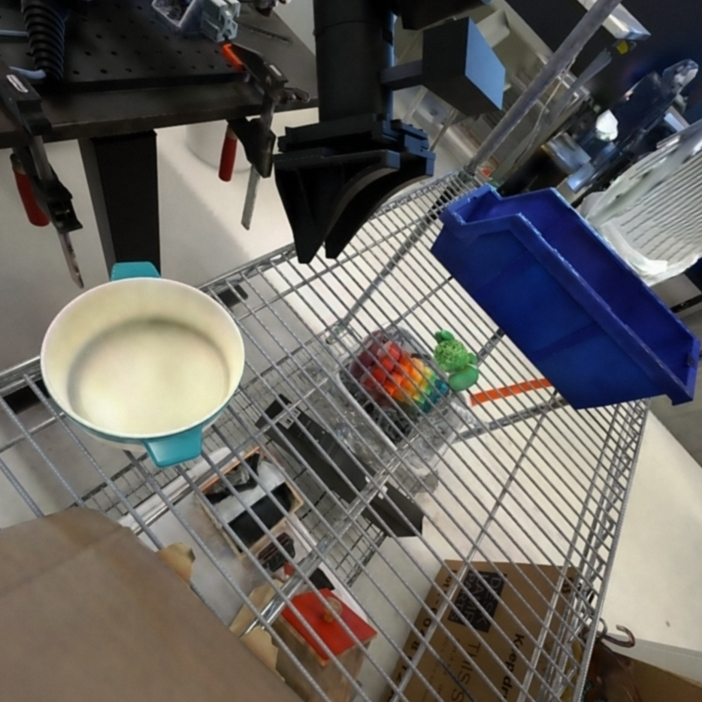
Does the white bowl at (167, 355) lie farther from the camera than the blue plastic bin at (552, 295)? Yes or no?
No.
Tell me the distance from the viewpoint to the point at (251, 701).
About 0.212 m.
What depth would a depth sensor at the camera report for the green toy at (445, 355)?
About 0.429 m.
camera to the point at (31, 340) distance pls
About 0.895 m.
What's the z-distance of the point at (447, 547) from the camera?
About 1.129 m.
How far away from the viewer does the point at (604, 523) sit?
About 0.485 m.
